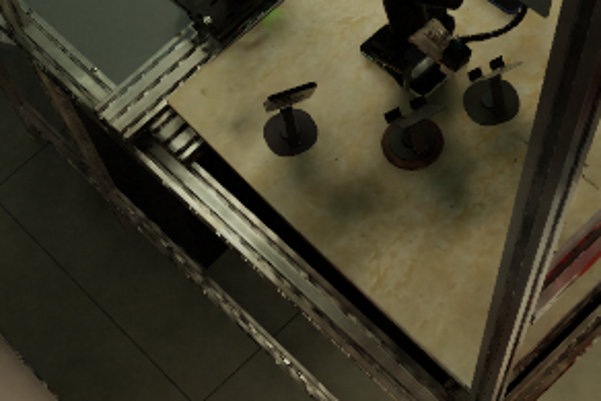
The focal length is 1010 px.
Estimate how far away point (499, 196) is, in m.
1.51
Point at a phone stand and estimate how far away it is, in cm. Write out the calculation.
Pixel: (410, 140)
Opposite edges: (411, 170), (415, 99)
Apparent size = √((415 - 411)² + (170 - 99)²) = 71 px
Physical size ≈ 10.6 cm
Depth = focal length × physical size / apparent size = 1010 × 10.6 / 71 = 150.8 cm
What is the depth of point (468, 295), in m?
1.47
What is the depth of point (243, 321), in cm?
215.9
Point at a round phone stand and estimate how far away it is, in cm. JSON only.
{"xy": [289, 128], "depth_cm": 156.1}
